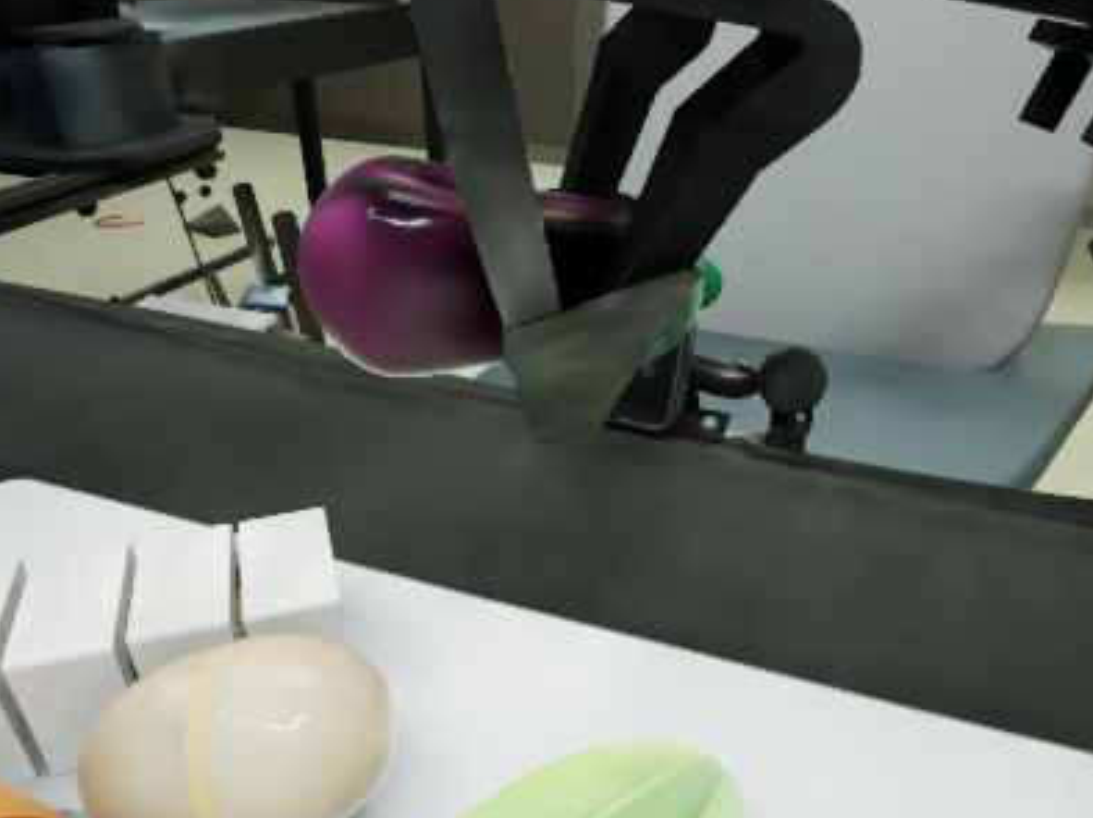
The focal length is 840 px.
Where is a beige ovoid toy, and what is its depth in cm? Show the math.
Location: (281, 758)
Endpoints: (186, 745), (396, 745)
Size in pixels = 396 - 186 = 210 px
Physical size: about 3.9 cm
Depth = focal length * physical size / size in pixels = 840 * 3.9 / 210 = 15.6 cm
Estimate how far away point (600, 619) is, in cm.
25.0
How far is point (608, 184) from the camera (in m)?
0.167
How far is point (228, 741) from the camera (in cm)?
15.4
